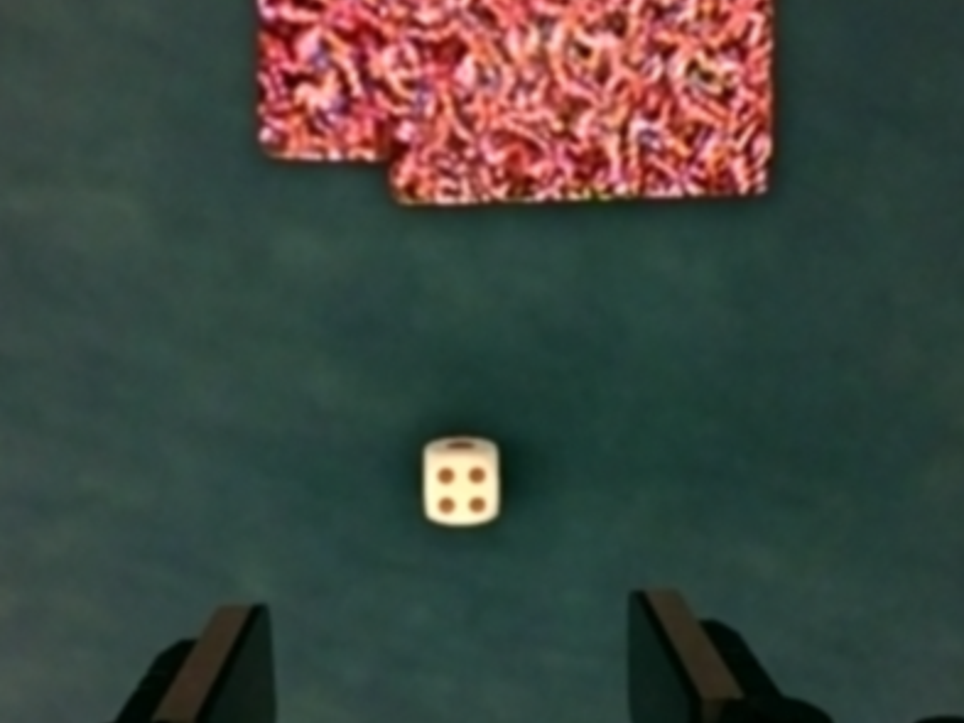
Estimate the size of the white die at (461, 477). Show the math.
Actual size: about 2.0 cm
Opposite edges: (461, 439), (461, 523)
Size in pixels = 523 - 439 = 84 px
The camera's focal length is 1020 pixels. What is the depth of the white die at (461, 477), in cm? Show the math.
Distance = focal length * actual size / size in pixels = 1020 * 2.0 / 84 = 24.3 cm
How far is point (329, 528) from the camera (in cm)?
25.3
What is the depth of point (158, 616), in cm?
25.7
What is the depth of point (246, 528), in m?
0.253
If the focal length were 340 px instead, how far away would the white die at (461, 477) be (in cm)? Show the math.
Distance = focal length * actual size / size in pixels = 340 * 2.0 / 84 = 8.1 cm
